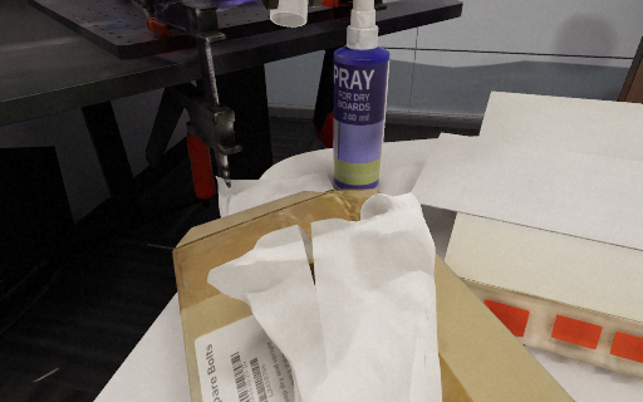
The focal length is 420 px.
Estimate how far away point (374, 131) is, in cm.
39.6
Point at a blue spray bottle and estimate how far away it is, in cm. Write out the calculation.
Pixel: (361, 112)
Endpoints: (334, 117), (385, 118)
Apparent span = sqrt((385 - 334)**2 + (118 - 117)**2) = 51 px
True span ~ 4.9 cm
Depth = focal length * true span / apparent span = 420 * 4.9 / 51 = 40.4 cm
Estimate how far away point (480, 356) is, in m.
0.195
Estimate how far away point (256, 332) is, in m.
0.218
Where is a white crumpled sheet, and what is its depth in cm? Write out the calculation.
Pixel: (362, 308)
Endpoints: (247, 305), (435, 296)
Apparent span = sqrt((435 - 247)**2 + (305 - 296)**2) = 188 px
True span ~ 7.5 cm
Depth = focal length * true span / apparent span = 420 * 7.5 / 188 = 16.8 cm
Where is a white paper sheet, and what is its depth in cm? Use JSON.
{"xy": [604, 205], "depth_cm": 33.0}
